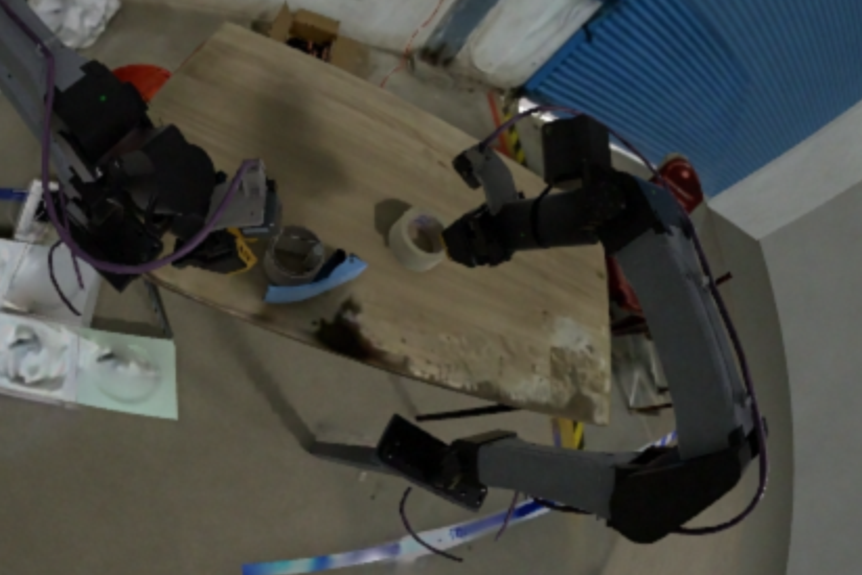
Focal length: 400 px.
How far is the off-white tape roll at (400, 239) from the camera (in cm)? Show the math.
Actual size ≈ 11.1 cm
Opposite edges: (398, 261), (442, 217)
Size in the image = √((442 − 398)² + (261 − 217)²) = 62 px
Depth = focal length × actual size ÷ size in the image = 400 × 11.1 ÷ 62 = 71.6 cm
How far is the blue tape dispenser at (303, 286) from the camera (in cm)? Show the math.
Actual size ≈ 13.9 cm
Opposite edges: (273, 303), (357, 257)
Size in the image = √((357 − 273)² + (303 − 257)²) = 96 px
Depth = focal length × actual size ÷ size in the image = 400 × 13.9 ÷ 96 = 57.9 cm
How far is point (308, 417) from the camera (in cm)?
120.1
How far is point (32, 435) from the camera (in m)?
0.761
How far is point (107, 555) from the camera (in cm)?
72.4
